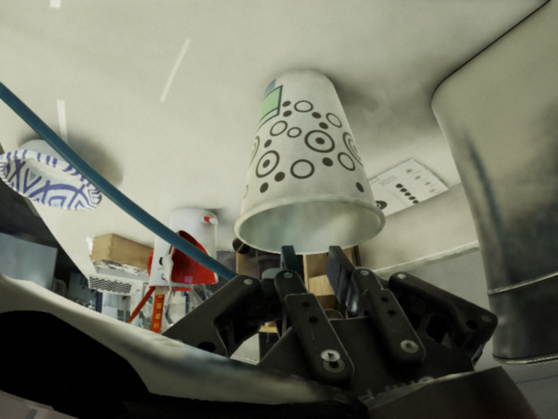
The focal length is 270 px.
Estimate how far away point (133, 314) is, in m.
0.412
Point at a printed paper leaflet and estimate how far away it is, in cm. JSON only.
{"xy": [385, 188], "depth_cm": 34.8}
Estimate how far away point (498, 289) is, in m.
0.122
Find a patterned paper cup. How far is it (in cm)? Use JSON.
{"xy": [290, 146], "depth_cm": 13.5}
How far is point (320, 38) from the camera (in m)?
0.150
